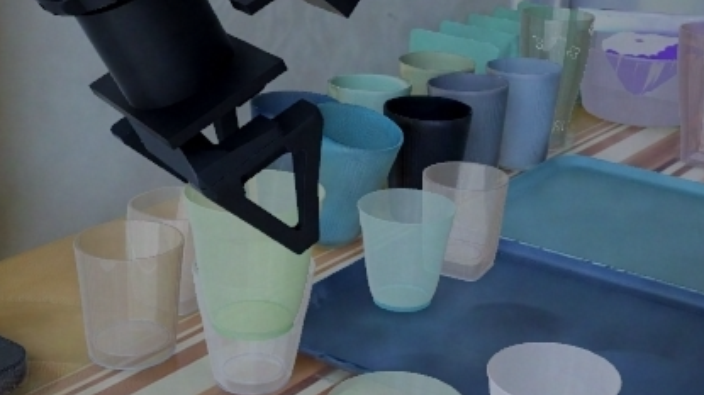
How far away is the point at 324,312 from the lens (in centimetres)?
86.1

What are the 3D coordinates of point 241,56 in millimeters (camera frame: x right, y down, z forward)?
(-52, -67, 559)

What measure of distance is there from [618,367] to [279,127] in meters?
0.366

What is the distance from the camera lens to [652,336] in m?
0.839

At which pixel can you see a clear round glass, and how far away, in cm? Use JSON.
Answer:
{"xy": [146, 292], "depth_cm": 75.9}

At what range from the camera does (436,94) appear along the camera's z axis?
1089 mm

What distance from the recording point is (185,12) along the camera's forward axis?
21.03 inches

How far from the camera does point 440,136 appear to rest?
0.988 metres

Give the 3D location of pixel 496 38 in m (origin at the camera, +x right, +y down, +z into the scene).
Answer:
(0.171, -0.188, 1.354)

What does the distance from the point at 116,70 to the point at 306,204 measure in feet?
0.365

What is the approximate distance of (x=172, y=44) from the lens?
0.534 m

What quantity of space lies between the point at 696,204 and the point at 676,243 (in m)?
0.113

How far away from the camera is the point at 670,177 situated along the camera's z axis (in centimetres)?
114.6

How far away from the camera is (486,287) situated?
35.88 inches
